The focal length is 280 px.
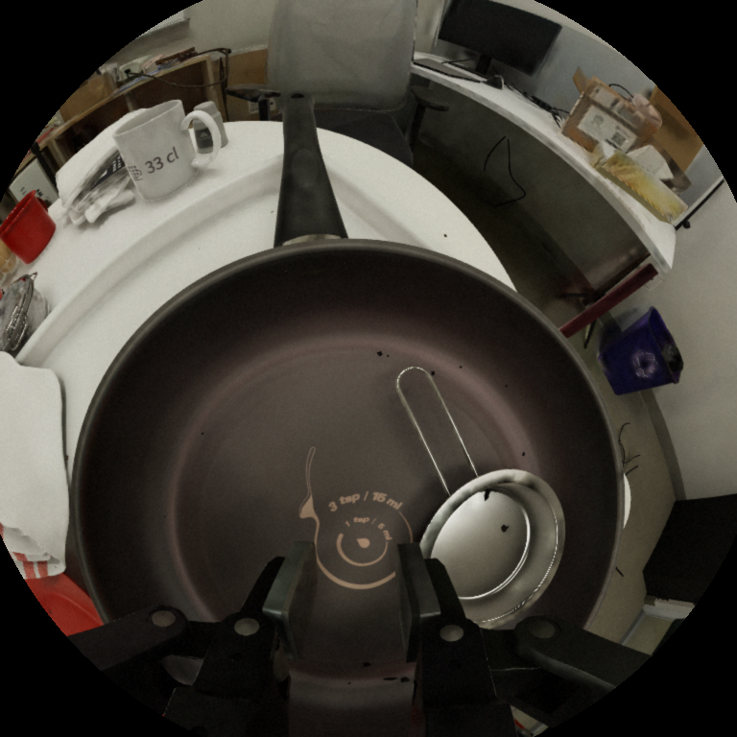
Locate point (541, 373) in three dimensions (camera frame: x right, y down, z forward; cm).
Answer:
(11.0, 0.3, 15.3)

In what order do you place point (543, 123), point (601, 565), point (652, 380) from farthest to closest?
1. point (652, 380)
2. point (543, 123)
3. point (601, 565)

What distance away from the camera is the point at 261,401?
0.15 metres

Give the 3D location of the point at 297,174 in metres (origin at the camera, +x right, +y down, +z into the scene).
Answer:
(-0.043, -0.116, 0.135)

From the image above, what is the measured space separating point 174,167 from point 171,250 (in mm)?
116

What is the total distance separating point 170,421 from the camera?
0.438 feet

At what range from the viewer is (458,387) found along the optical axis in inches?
6.83

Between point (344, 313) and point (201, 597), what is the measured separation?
0.20m

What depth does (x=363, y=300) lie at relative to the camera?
0.540 ft

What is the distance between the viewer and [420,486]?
150 millimetres

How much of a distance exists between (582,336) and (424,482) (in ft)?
4.90

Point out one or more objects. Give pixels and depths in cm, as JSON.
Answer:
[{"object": "small round metal container", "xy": [472, 542], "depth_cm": 14.0}, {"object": "folded white cloths", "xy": [106, 199], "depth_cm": 18.2}, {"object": "white mug", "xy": [154, 164], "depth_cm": 17.0}]

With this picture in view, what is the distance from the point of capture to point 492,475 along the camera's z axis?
0.13m

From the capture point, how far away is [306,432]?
0.15 meters

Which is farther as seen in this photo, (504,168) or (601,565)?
(504,168)

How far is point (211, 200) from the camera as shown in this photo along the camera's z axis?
18.1 centimetres

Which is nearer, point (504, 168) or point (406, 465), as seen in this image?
point (406, 465)

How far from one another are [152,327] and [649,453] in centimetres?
205.2
